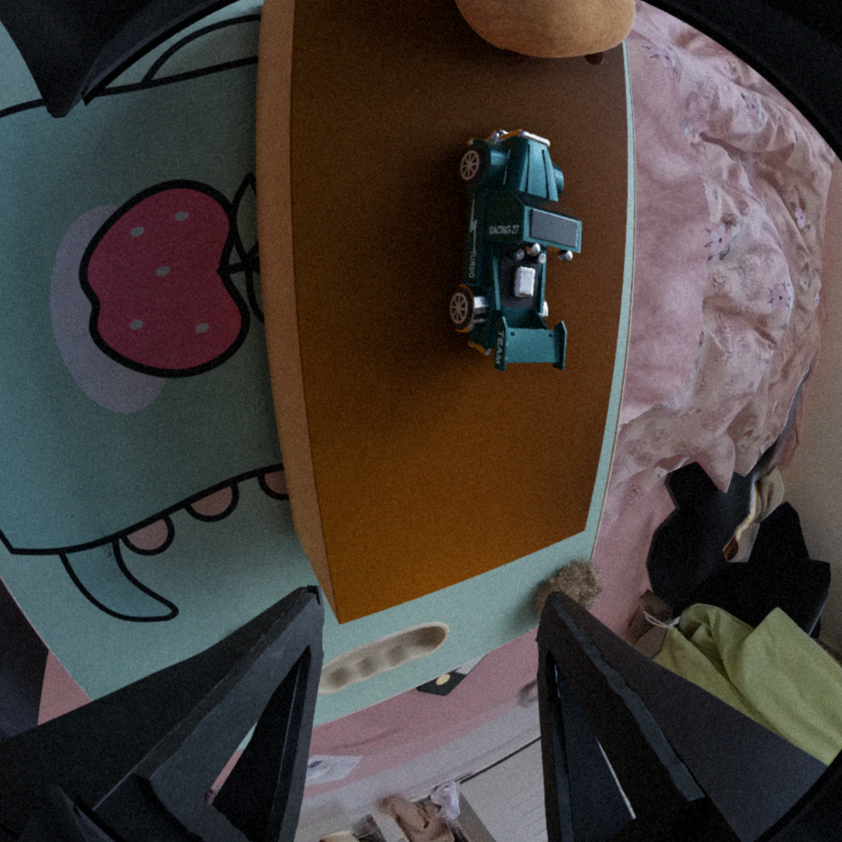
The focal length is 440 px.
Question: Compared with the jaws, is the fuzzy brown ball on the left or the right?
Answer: From the hand's current position, the fuzzy brown ball is to the right.

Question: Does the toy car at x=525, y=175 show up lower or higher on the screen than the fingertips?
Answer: The toy car at x=525, y=175 is higher in the frame.

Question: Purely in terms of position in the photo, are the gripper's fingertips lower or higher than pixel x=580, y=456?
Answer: In the photo, the gripper's fingertips appear lower than pixel x=580, y=456.

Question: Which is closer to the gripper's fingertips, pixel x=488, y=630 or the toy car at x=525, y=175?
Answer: Weighing pixel x=488, y=630 against the toy car at x=525, y=175, the one closer to the hand is the toy car at x=525, y=175.

